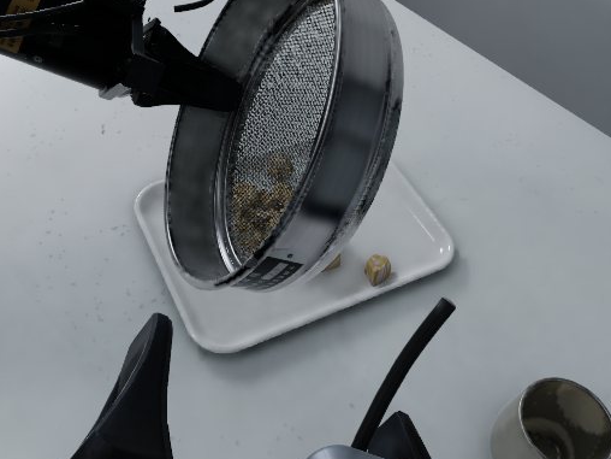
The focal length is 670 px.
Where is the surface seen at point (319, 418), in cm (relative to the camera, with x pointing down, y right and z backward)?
(14.6, 1.1, -52.4)

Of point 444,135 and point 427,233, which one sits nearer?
point 427,233

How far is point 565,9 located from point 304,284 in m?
0.870

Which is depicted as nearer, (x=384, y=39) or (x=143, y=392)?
(x=143, y=392)

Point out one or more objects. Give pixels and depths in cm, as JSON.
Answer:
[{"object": "metal cup", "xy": [549, 413], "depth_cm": 51.6}]

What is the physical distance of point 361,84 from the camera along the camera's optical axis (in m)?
0.323

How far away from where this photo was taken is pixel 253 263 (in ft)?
1.106

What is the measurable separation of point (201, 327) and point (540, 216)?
36.0 cm

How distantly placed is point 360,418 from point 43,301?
0.276 m

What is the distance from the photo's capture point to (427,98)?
776 mm

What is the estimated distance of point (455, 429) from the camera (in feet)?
1.740

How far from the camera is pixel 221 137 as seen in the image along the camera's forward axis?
1.639ft

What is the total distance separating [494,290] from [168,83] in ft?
1.137

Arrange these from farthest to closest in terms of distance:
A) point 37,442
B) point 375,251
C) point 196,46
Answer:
1. point 196,46
2. point 375,251
3. point 37,442

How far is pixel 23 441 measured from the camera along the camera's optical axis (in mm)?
489

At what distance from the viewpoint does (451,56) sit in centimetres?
83.2

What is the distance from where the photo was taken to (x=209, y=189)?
0.488 meters

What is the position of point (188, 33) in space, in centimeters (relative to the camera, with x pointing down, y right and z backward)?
(-23.7, -14.2, -80.3)
